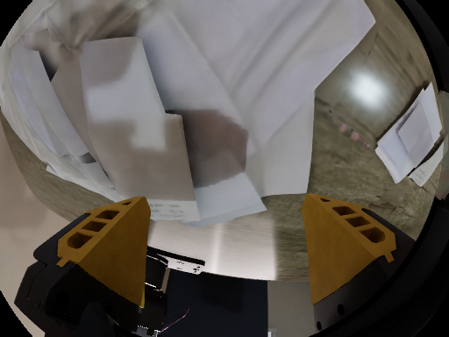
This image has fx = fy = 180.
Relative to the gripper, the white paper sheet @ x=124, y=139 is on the left.
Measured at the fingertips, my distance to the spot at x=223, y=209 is 7.8 centimetres.
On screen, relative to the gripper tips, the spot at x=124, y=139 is higher.
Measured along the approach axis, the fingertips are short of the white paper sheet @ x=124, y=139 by 2.0 centimetres.
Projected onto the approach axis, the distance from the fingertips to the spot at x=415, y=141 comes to 2.9 centimetres.
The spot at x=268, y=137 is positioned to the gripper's right.
